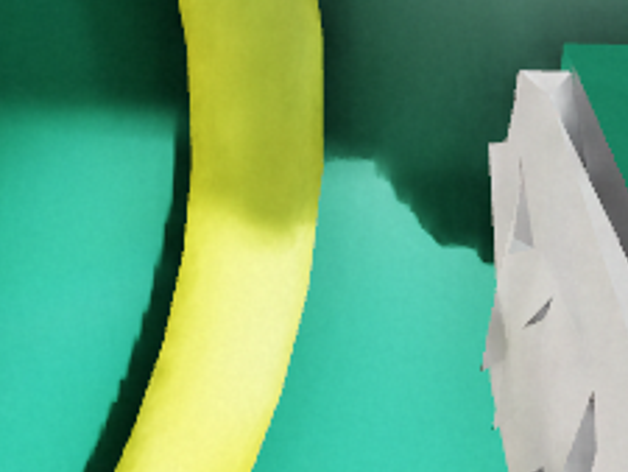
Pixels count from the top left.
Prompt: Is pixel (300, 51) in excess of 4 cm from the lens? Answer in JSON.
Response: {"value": true}

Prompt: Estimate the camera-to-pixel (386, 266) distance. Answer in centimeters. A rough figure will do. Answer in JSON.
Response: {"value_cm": 8}

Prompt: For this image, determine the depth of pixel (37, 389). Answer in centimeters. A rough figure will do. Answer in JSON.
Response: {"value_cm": 8}

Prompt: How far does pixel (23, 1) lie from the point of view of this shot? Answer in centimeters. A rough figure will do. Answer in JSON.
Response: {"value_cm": 7}

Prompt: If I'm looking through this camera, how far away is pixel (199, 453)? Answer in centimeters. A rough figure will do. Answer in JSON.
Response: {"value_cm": 8}

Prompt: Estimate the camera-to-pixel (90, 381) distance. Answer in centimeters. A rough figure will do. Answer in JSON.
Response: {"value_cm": 8}

